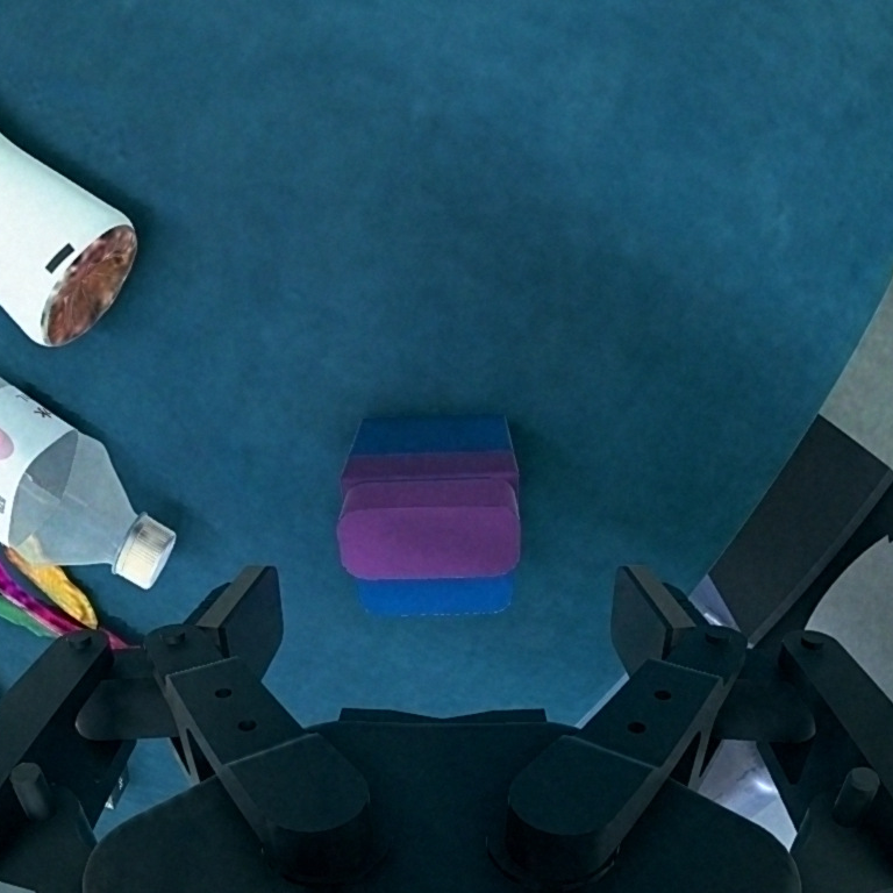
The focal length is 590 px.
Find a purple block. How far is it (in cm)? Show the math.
Location: (465, 547)
Endpoints: (338, 519), (518, 513)
Size in the image = √((518 − 338)² + (519 − 513)²) = 180 px
Physical size ≈ 6.0 cm
Distance from the camera = focal length × physical size ÷ size in the image = 590 × 6.0 ÷ 180 = 19.7 cm
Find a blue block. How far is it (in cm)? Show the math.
Location: (383, 430)
Endpoints: (354, 437), (509, 433)
Size in the image = √((509 − 354)² + (437 − 433)²) = 155 px
Physical size ≈ 6.4 cm
Distance from the camera = focal length × physical size ÷ size in the image = 590 × 6.4 ÷ 155 = 24.4 cm
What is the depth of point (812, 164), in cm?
20.9
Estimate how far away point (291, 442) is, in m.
0.27
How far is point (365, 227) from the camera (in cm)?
22.7
